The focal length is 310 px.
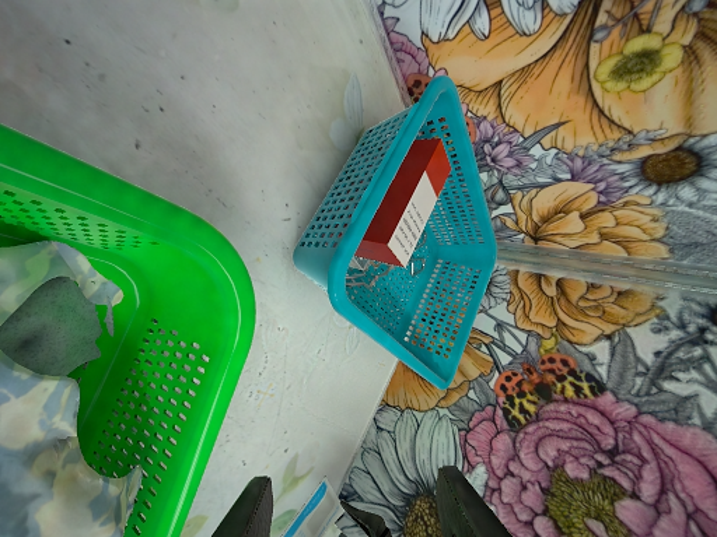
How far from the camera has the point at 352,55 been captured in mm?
338

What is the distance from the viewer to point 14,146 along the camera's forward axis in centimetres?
10.2

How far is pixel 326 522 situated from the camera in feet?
1.517

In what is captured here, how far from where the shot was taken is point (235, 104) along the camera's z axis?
252mm

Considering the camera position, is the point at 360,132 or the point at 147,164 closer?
the point at 147,164

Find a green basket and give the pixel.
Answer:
[38,182]

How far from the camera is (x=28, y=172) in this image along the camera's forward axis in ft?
0.347

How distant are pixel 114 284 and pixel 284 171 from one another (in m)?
0.169

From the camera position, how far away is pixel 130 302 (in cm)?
21.7

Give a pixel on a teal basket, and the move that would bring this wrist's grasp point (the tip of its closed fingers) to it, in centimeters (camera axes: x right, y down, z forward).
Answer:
(318, 266), offset (-3.4, -6.3, 18.4)

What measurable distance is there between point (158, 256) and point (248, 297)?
0.186 feet

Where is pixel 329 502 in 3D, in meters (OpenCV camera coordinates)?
(-0.043, 0.350, 0.458)

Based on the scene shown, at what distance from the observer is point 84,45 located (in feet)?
0.591

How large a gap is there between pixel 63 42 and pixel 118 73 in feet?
0.084

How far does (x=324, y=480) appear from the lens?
44.5 cm

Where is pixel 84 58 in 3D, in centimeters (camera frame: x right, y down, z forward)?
(-16.1, -12.4, 18.1)

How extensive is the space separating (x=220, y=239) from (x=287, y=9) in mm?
241

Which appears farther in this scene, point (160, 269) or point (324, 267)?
point (324, 267)

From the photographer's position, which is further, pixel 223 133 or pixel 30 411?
pixel 223 133
